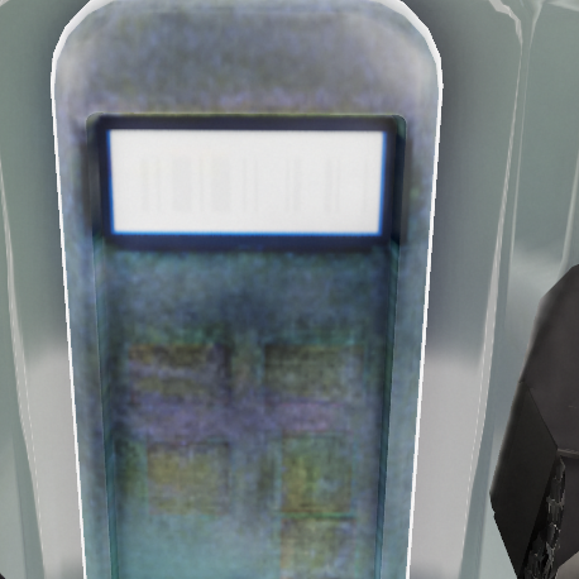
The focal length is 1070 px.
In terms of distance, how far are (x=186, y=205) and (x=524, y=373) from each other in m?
0.059

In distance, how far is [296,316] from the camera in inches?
6.23

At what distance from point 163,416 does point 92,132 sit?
0.045 m

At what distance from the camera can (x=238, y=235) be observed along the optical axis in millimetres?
154

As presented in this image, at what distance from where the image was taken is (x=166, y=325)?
158 mm

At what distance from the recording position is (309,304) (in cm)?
15.8

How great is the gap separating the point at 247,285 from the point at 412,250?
24 millimetres

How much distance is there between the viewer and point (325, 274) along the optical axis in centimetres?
15.6

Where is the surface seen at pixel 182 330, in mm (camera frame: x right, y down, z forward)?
(-16, 6, 159)

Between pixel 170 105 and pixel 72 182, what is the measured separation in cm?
1.7

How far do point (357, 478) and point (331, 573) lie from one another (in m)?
0.018

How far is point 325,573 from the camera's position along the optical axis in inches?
6.86

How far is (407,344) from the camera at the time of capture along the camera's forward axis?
15.7 centimetres

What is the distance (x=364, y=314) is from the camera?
0.158 m

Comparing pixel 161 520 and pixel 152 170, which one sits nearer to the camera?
pixel 152 170

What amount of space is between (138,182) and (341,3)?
0.037m

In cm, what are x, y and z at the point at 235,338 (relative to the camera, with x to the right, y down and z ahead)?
(-0.8, 0.7, 15.9)

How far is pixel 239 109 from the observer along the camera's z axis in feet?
0.470

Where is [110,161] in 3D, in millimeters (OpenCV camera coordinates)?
(-25, -18, 149)
